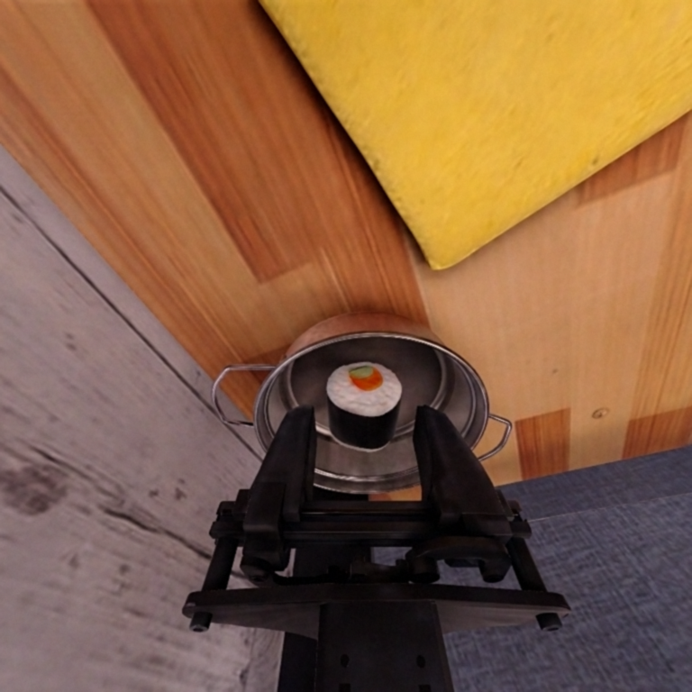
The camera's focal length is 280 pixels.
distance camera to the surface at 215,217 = 4in
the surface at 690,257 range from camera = 4in
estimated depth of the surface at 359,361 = 5in
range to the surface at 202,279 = 5in
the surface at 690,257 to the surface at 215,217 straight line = 7in
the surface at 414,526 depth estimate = 4in
